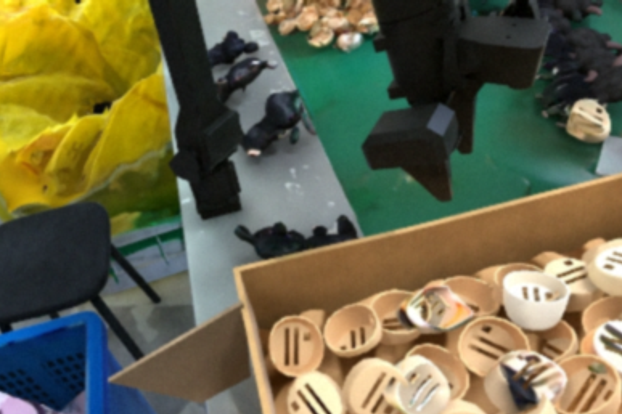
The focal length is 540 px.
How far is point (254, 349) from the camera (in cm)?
47.5
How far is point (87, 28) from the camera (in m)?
1.719
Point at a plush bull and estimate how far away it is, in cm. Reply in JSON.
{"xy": [603, 90], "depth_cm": 81.0}
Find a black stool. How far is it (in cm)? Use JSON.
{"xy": [7, 259], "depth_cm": 121.5}
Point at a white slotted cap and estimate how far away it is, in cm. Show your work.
Position in the image: (500, 379)
Opposite edges: (485, 390), (564, 370)
Apparent size = sqrt((564 - 485)^2 + (390 - 370)^2) = 81 px
Real size: about 6.5 cm
Distance = focal length * real size / apparent size = 540 * 6.5 / 81 = 43.3 cm
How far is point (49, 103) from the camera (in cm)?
163.3
